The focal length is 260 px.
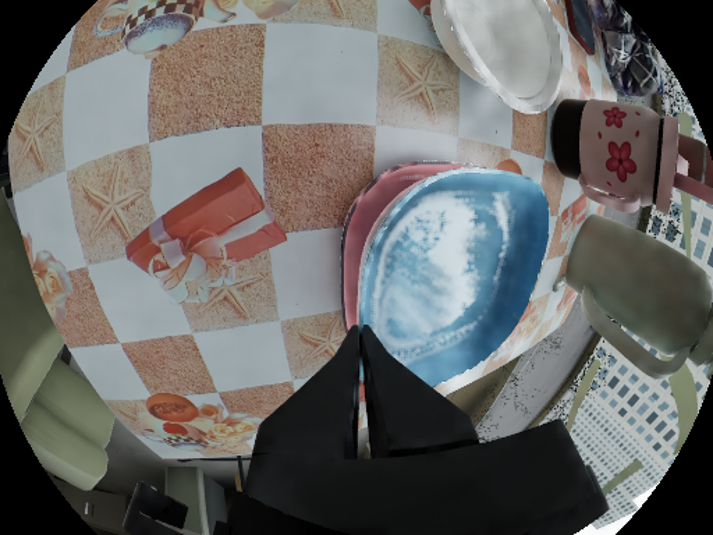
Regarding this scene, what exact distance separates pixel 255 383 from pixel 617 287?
18.28 inches

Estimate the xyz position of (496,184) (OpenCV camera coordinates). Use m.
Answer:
(0.082, -0.048, 0.129)

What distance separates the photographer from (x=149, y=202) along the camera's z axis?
0.111 m

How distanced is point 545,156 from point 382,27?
0.210 m

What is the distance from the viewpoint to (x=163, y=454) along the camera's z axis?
0.189 metres

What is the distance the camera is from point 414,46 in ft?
0.400

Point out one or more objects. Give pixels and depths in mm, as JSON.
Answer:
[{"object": "pink container", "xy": [606, 133], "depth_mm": 127}, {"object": "grey-green container", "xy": [637, 290], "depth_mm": 196}]

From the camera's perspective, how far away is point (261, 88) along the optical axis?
108mm

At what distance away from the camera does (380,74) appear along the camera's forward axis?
0.126 m

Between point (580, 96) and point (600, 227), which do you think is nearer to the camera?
point (580, 96)

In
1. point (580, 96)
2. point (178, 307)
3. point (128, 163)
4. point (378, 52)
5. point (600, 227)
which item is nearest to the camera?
point (128, 163)

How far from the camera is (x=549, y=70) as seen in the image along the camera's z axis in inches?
4.63

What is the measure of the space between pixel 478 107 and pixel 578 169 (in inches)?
5.44

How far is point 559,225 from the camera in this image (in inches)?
10.50

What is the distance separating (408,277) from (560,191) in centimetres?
26.7

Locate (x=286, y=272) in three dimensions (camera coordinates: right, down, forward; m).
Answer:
(-0.046, 0.003, 0.162)

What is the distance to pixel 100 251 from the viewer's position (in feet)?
0.345

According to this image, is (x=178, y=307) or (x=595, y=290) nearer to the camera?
(x=178, y=307)
